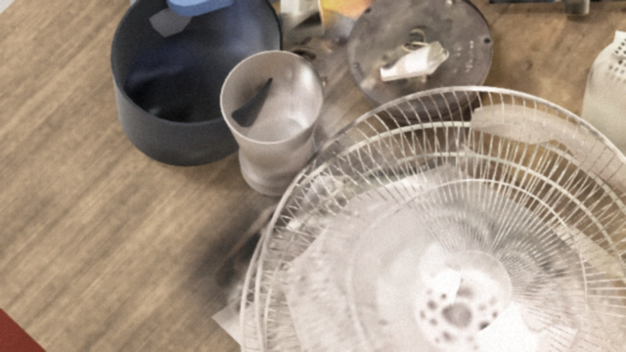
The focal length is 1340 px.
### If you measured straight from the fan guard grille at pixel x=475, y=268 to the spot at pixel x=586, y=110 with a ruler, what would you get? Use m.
About 0.22 m.

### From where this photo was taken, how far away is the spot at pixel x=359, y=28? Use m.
About 1.61 m.

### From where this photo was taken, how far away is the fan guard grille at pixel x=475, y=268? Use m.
About 1.49 m.

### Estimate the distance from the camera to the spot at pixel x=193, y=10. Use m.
About 1.63 m.

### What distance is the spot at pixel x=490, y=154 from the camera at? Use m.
About 1.51 m.

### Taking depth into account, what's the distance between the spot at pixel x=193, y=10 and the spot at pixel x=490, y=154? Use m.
About 0.41 m.

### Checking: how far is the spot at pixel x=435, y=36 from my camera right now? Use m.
About 1.58 m.

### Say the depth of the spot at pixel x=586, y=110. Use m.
About 1.52 m.

